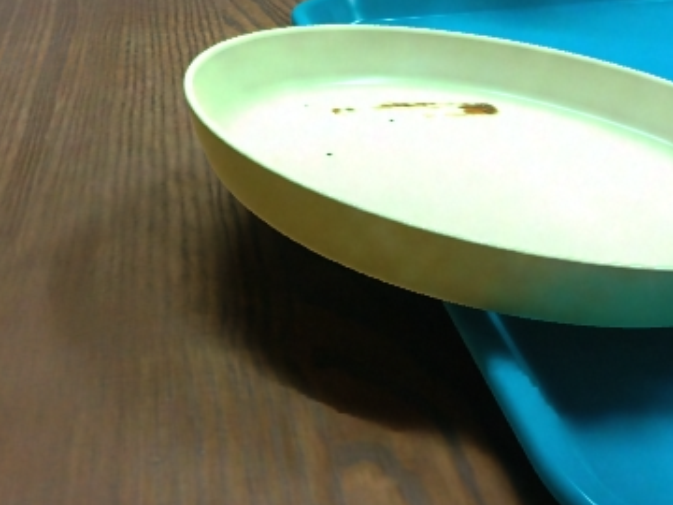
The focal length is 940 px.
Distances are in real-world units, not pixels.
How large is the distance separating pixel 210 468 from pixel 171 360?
42 millimetres

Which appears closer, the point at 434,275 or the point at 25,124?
the point at 434,275

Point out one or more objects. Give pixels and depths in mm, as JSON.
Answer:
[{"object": "plate", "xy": [359, 115], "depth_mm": 311}]

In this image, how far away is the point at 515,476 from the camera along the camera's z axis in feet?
0.633

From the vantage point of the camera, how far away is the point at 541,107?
0.347 m

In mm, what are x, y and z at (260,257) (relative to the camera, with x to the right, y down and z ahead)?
(-22, 1, 275)

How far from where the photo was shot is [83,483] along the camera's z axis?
7.51 inches

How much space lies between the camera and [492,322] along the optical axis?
0.688 ft

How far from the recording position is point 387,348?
23.3 cm

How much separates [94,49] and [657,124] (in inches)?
10.90

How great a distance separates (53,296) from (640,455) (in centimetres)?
15.6

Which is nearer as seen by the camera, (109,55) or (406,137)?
(406,137)

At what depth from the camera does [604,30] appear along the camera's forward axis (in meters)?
0.463

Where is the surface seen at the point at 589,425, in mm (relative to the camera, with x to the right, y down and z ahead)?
(53, 37, 201)

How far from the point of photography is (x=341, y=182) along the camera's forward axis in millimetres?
257

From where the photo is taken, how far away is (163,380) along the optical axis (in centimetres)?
22.2

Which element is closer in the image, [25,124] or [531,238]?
[531,238]

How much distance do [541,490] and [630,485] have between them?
0.017 meters
